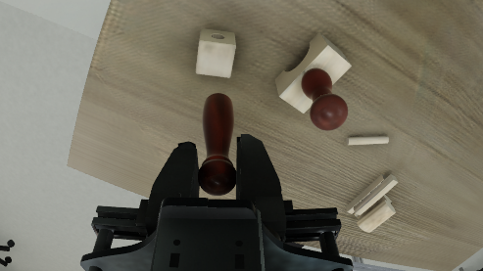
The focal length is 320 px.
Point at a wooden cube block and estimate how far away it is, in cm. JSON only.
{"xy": [216, 56], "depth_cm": 24.6}
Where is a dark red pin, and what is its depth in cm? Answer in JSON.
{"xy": [216, 181], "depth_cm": 14.2}
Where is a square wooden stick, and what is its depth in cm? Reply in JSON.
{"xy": [367, 201], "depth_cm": 36.8}
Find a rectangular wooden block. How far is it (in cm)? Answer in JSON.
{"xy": [290, 83], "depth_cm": 26.1}
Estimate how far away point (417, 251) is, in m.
0.493
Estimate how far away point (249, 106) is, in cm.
30.9
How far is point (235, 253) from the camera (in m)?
0.076
